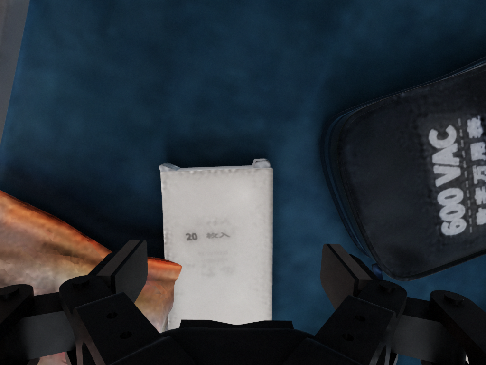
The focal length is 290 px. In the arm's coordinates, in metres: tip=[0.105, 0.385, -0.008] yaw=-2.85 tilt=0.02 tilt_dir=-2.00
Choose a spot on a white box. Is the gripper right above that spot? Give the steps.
White box: pixel (210, 283)
Spot straight below the gripper: (233, 223)
Error right in the image ≈ -0.015 m
Error up in the image ≈ -0.044 m
Image right, in the arm's axes = (cos(yaw), sin(yaw)) = (cos(-2.85), sin(-2.85)) = (-0.958, -0.287)
Image up, in the arm's axes = (-sin(yaw), cos(yaw)) = (0.287, -0.958)
Move = error right · image right + error up · image up = -0.015 · (-0.958, -0.287) + (-0.044) · (0.287, -0.958) = (0.002, 0.046) m
Goal = tip + move = (0.105, 0.385) + (0.002, 0.046) = (0.107, 0.431) m
Distance to move = √(0.002² + 0.046²) = 0.046 m
Lined up (within 0.02 m)? 0.046 ≥ 0.02, so no
